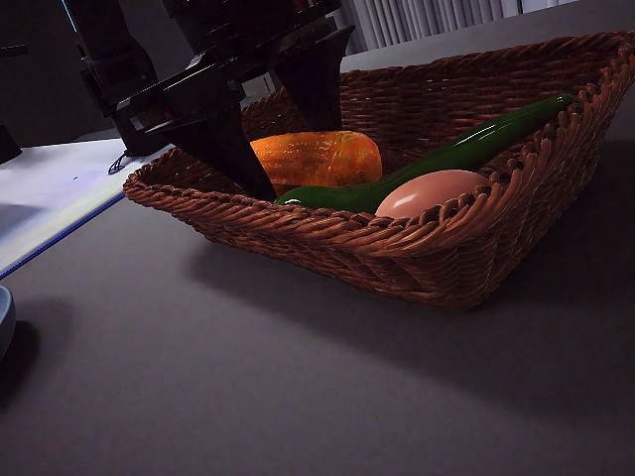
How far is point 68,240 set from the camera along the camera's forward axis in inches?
19.99

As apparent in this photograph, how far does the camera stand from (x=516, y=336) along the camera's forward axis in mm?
199

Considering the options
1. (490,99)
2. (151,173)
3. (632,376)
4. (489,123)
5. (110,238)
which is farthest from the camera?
(110,238)

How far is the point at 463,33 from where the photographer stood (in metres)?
0.682

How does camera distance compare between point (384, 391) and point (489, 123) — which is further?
point (489, 123)

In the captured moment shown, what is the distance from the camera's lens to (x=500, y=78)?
1.009ft

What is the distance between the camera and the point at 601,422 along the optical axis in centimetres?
15.8

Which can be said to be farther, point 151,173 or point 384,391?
point 151,173

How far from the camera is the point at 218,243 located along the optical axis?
37.4cm

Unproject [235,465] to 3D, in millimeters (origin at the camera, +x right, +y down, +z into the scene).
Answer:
(-31, 86, 193)

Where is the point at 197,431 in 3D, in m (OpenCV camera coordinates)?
(-0.050, 0.082, 0.215)

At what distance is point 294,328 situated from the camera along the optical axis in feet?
0.832

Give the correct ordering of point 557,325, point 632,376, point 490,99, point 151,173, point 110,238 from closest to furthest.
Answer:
point 632,376 → point 557,325 → point 490,99 → point 151,173 → point 110,238

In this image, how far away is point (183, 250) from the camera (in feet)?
1.268

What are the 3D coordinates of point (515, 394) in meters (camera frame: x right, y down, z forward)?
(0.069, 0.054, 0.177)

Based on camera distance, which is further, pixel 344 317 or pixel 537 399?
pixel 344 317

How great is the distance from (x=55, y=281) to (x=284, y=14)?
0.292m

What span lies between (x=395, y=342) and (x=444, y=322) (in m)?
0.023

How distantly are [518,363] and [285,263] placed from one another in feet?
0.525

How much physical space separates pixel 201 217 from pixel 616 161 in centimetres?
22.9

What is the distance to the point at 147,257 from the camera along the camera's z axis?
0.399 metres

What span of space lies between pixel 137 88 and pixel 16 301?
0.324 metres

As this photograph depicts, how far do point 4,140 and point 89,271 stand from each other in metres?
0.692
